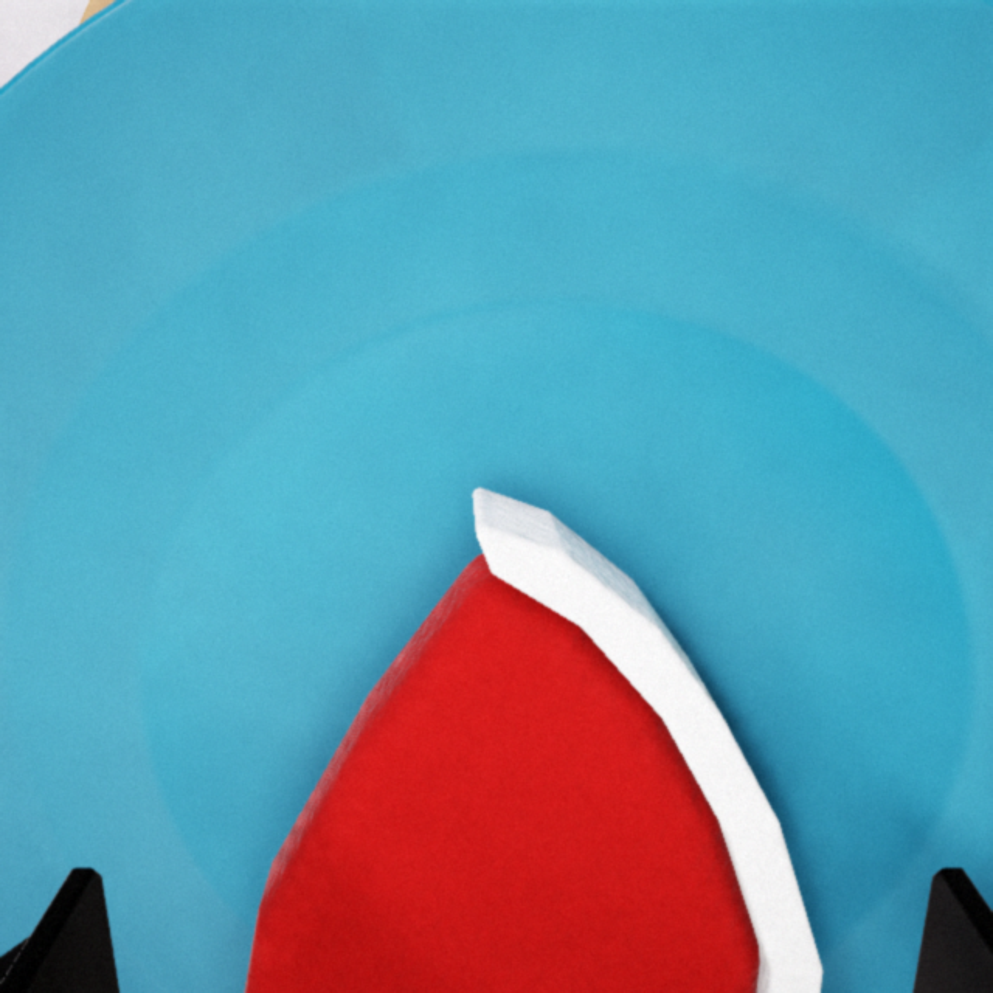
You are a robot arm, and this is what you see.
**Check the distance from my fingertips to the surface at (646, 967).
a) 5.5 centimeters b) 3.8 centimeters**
a

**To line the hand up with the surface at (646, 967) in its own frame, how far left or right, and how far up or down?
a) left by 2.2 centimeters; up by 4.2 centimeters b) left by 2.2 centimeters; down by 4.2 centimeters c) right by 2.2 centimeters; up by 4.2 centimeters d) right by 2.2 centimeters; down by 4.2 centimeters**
d

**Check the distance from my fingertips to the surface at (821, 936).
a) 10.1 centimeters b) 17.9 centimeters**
a

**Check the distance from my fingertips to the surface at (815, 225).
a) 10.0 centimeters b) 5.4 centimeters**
a

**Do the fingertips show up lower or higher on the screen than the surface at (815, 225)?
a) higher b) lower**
b

